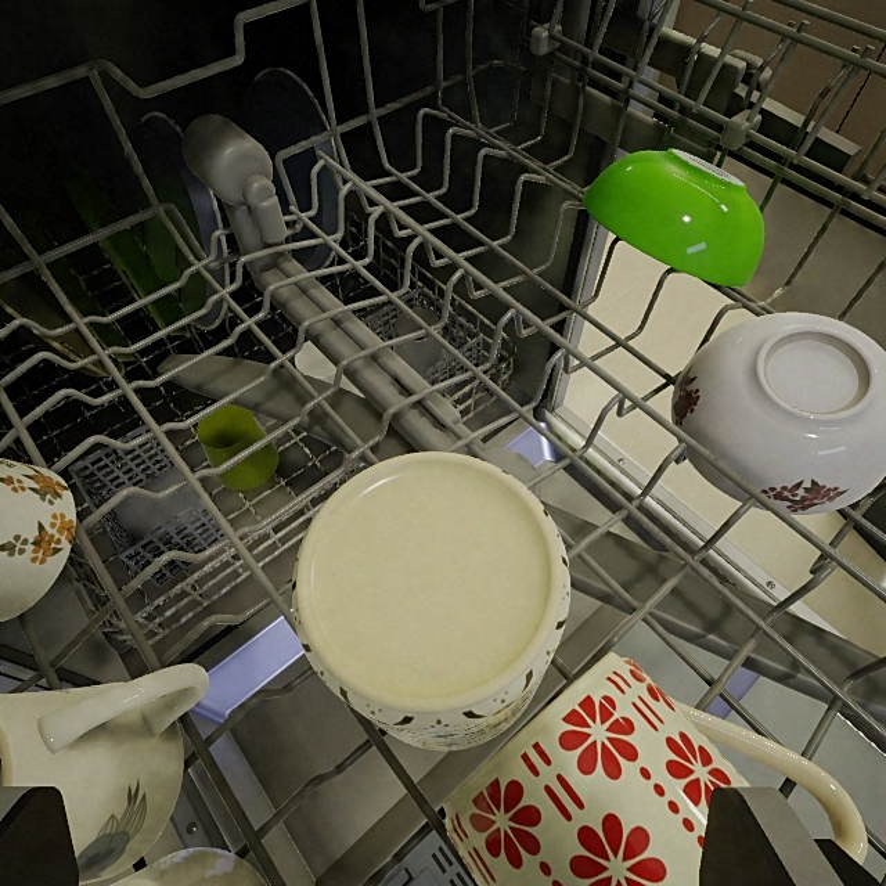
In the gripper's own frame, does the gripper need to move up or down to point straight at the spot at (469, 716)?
down
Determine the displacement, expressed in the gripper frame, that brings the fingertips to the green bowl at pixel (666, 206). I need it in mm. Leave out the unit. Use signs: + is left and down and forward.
(-122, -110, +249)
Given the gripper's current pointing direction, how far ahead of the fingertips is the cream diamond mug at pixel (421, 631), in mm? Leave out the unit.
68
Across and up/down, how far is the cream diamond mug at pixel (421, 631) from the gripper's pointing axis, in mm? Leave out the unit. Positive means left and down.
(-2, +17)
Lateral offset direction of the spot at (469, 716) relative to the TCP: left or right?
right
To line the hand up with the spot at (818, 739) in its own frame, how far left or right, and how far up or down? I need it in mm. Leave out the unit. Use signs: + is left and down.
(-145, +89)
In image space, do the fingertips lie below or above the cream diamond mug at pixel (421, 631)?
below
